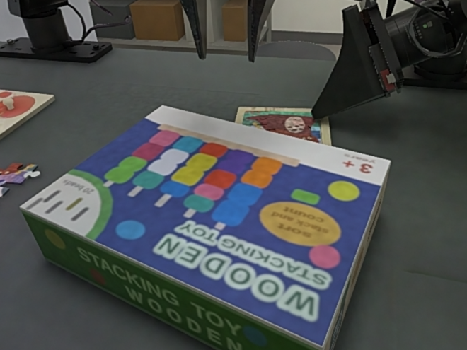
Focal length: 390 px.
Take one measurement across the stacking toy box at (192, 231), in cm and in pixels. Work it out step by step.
True size: about 17.4 cm
Opposite edges: (162, 320), (230, 121)
Size in the image = sqrt((230 - 162)^2 + (320 - 121)^2) = 210 px
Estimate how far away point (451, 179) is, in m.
0.368
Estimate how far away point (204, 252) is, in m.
0.236
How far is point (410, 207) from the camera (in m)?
0.340
